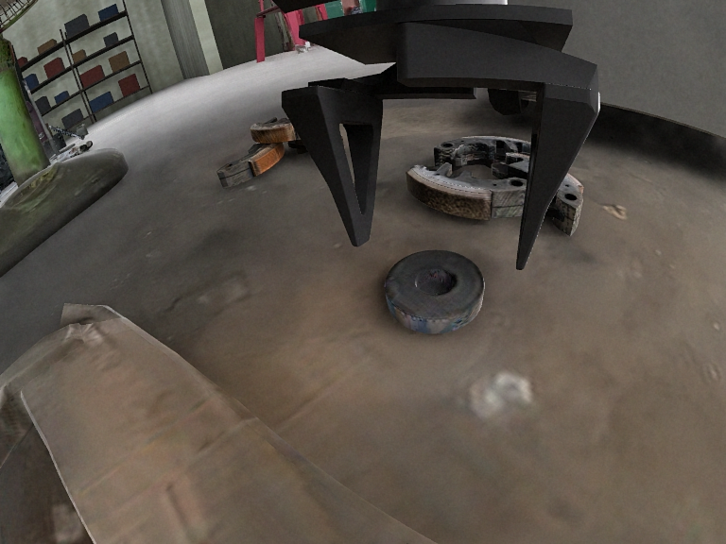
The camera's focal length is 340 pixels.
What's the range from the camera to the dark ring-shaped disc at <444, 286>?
165 mm.
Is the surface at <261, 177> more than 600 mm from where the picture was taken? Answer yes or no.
No.
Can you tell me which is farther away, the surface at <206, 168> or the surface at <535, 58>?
The surface at <206, 168>.
